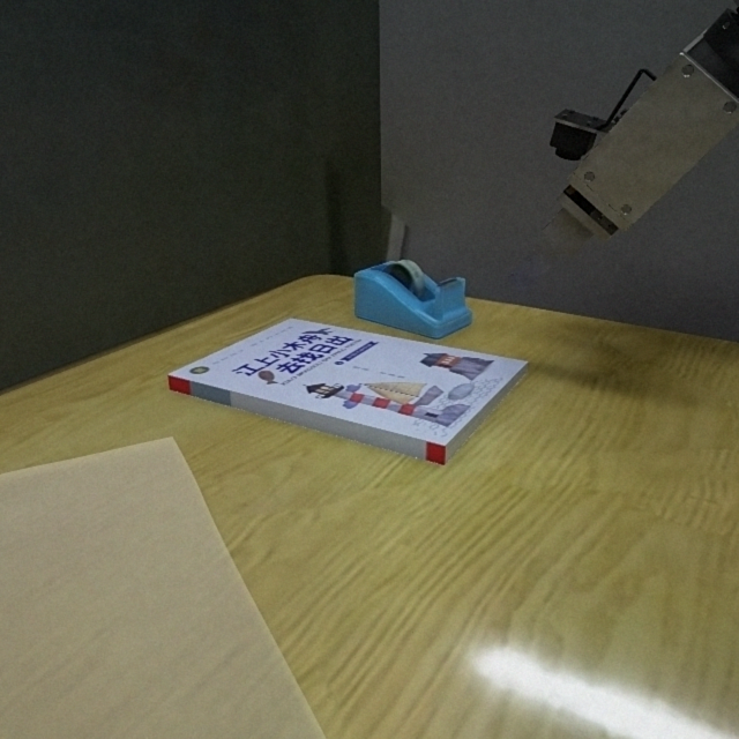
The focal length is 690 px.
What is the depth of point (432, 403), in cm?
43.4
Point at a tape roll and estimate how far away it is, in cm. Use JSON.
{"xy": [401, 270], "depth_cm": 58.8}
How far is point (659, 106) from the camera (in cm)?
34.6
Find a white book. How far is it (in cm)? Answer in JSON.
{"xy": [379, 390], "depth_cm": 45.2}
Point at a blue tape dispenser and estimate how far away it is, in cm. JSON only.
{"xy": [398, 303], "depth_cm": 57.7}
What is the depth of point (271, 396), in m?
0.445
